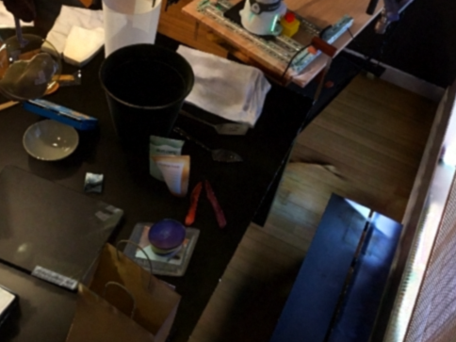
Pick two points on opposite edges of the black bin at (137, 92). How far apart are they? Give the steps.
True size: about 26.3 cm
Opposite edges: (109, 107), (194, 82)
Size in the image = sqrt((194 - 109)^2 + (107 - 82)^2) = 89 px
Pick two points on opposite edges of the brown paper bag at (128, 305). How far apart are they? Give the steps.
True size: about 22.9 cm
Opposite edges: (77, 292), (174, 318)
Size in the image = sqrt((174 - 77)^2 + (318 - 292)^2) = 100 px
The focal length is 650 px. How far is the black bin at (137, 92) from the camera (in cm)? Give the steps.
Depth = focal length * true size / size in the image = 650 * 26.3 / 89 = 192.1 cm
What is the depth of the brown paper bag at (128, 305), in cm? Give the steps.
Depth = focal length * true size / size in the image = 650 * 22.9 / 100 = 148.8 cm
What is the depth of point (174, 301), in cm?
150.4
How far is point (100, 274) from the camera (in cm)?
158.2
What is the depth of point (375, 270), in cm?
227.3
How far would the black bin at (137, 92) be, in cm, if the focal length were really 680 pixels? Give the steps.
Depth = focal length * true size / size in the image = 680 * 26.3 / 89 = 200.9 cm
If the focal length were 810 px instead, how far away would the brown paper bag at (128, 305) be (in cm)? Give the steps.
Depth = focal length * true size / size in the image = 810 * 22.9 / 100 = 185.5 cm
